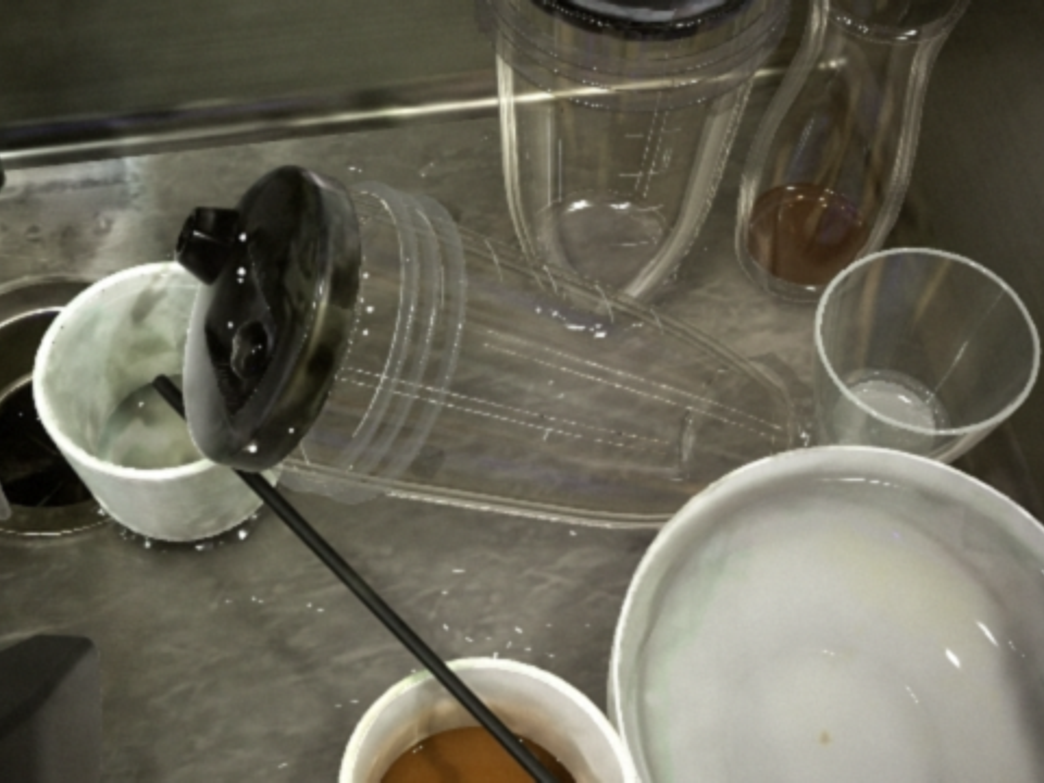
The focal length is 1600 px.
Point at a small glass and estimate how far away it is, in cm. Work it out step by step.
Position in the image: (910, 309)
Endpoints: (813, 337), (1037, 372)
Apparent size = sqrt((1037 - 813)^2 + (372 - 337)^2) = 227 px
Physical size ≈ 7.6 cm
Depth = focal length * physical size / apparent size = 1600 * 7.6 / 227 = 53.6 cm
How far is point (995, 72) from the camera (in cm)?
58.8
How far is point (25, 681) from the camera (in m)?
0.10
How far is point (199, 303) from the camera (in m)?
0.53
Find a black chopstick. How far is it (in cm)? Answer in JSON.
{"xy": [525, 762], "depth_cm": 47.7}
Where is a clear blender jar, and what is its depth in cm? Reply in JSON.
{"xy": [616, 414], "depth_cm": 51.1}
